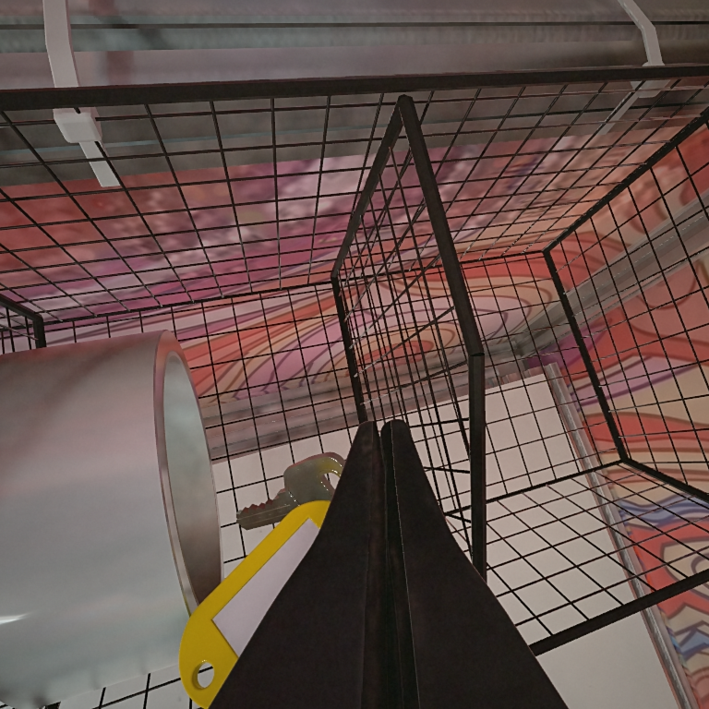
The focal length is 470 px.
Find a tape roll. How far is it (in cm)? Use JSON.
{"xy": [74, 542], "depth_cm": 9.3}
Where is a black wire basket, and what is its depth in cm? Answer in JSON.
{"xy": [65, 95], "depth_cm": 8.6}
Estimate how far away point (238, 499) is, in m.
0.426
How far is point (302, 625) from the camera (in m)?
0.052
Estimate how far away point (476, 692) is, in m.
0.046
